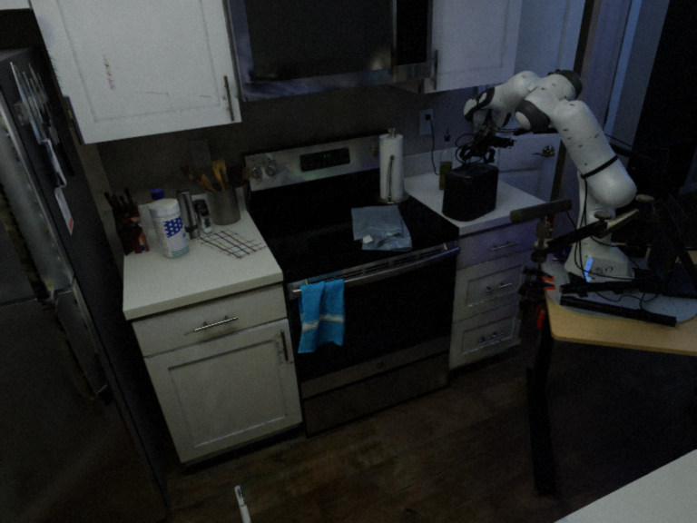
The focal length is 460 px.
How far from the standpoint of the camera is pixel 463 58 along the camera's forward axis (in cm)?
195.0

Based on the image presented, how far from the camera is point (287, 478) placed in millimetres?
1979

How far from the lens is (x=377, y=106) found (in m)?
2.251

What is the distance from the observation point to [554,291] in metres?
1.649

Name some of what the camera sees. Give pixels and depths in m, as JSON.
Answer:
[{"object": "oven bottom drawer", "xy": [400, 385], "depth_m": 2.223}, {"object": "black toaster", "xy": [470, 203], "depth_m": 1.920}, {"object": "cabinet door", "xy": [240, 366], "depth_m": 1.822}]

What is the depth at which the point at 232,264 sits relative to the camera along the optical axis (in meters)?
1.750

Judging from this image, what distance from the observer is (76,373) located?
1312 mm

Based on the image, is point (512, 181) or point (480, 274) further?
point (512, 181)

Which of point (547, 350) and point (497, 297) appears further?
point (497, 297)

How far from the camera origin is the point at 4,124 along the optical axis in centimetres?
103.7

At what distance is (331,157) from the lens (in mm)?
2146

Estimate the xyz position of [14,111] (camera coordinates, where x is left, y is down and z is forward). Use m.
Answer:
(0.812, -0.365, 1.129)

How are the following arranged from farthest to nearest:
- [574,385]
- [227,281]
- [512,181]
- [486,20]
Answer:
1. [512,181]
2. [574,385]
3. [486,20]
4. [227,281]

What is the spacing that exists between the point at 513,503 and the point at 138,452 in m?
1.422

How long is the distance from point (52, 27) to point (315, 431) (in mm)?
1812

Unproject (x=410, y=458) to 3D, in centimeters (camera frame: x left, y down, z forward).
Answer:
(-27.2, 86.3, 203.3)

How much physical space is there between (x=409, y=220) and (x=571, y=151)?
0.725m

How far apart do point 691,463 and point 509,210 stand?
127.1cm
